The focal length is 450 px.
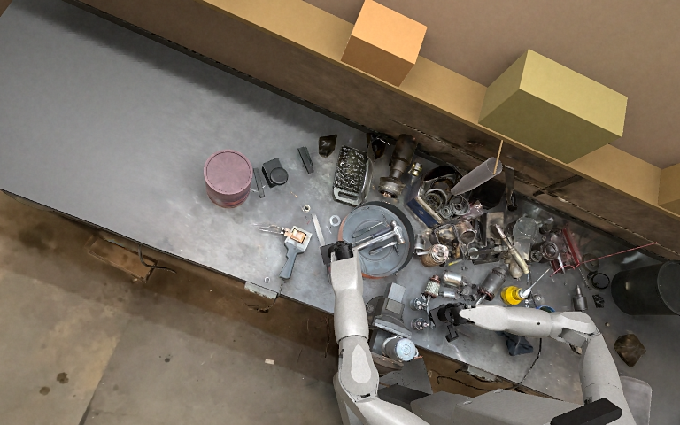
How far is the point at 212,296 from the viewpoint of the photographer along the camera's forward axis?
101.70 inches

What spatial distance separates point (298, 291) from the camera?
1.75m

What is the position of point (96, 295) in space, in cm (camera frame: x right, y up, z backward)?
(-133.2, -45.2, -244.0)

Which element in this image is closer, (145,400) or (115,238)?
(145,400)

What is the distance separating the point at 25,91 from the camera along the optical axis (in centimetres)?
169.4

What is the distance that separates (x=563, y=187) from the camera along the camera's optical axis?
189.0 centimetres

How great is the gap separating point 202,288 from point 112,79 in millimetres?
1259

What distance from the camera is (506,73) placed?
136.4 cm

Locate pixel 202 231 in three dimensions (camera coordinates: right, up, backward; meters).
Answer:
(-0.529, -0.073, -1.717)

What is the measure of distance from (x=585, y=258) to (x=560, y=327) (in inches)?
25.20

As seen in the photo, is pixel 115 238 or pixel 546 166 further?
pixel 115 238

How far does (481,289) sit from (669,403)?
3.447ft

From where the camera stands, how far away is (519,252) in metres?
1.95

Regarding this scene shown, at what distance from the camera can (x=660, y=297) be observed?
1842mm

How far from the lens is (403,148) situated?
1871 millimetres

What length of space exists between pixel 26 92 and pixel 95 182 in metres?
0.44

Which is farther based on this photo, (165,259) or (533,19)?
(165,259)
